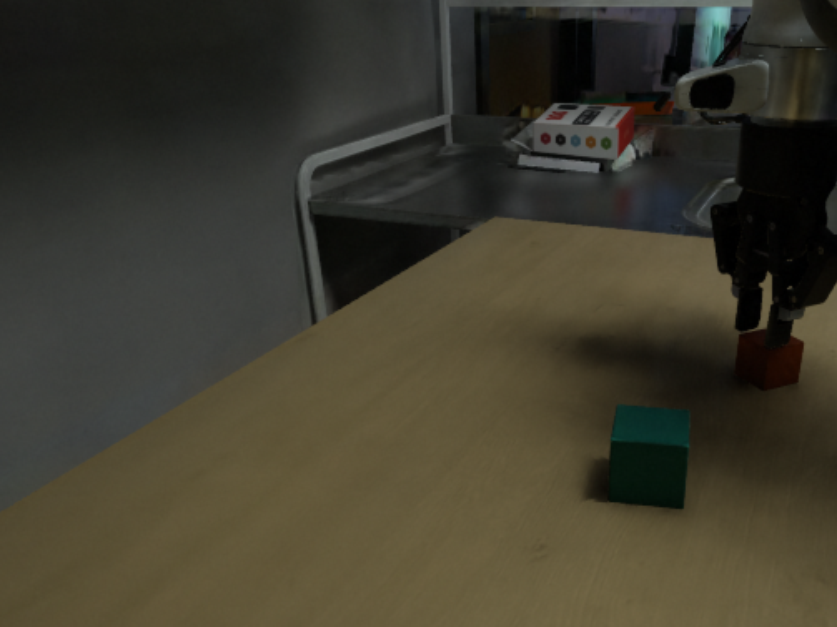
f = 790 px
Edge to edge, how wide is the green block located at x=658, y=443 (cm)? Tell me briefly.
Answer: Best guess: 5.1 cm.
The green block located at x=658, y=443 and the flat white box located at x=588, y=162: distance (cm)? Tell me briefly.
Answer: Estimated: 107.9 cm.
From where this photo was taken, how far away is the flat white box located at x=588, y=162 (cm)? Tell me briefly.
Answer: The camera is 148.1 cm from the flat white box located at x=588, y=162.
